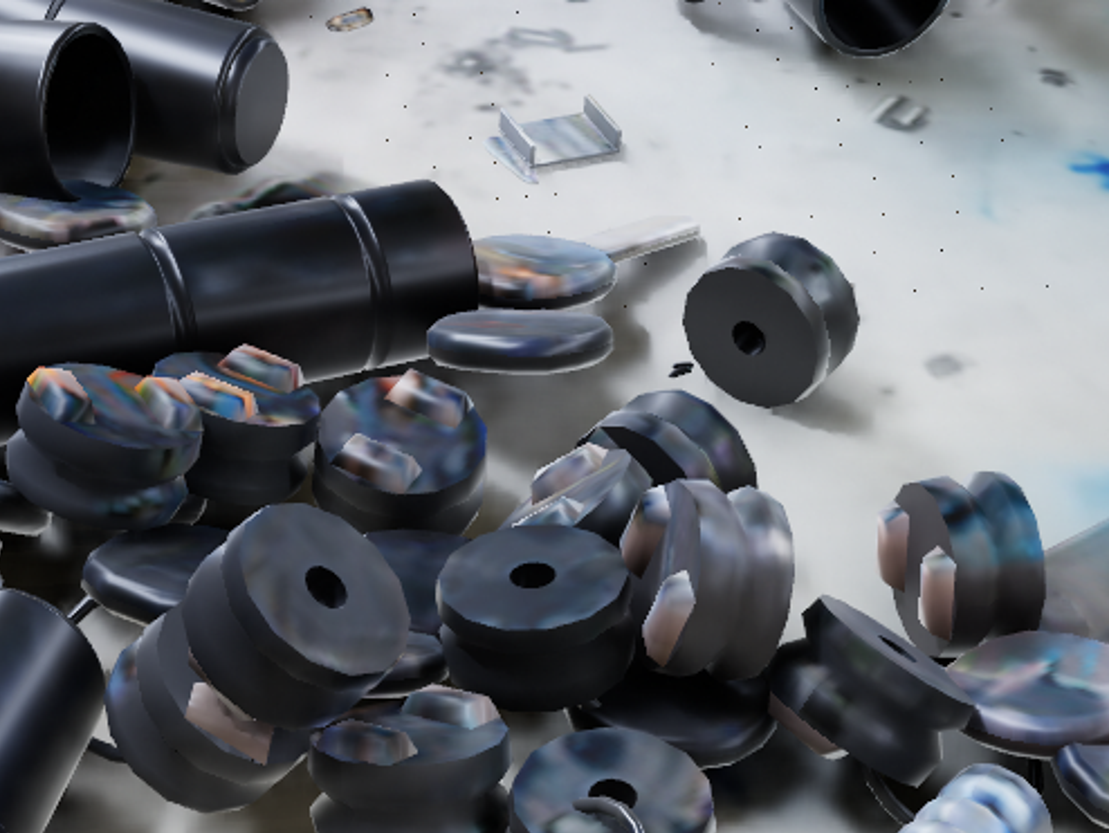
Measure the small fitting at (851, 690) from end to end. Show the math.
True size ≈ 2.0 cm
Endpoints: (783, 642), (942, 754)
Size in pixels = √((942 - 783)² + (754 - 642)²) = 194 px
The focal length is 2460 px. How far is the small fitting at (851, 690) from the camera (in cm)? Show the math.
Depth = focal length · true size / size in pixels = 2460 · 2.0 / 194 = 25.4 cm
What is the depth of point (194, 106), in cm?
34.1
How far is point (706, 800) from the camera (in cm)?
24.4
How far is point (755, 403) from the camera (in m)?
0.319
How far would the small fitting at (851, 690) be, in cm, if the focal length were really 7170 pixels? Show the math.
Depth = focal length · true size / size in pixels = 7170 · 2.0 / 194 = 73.9 cm
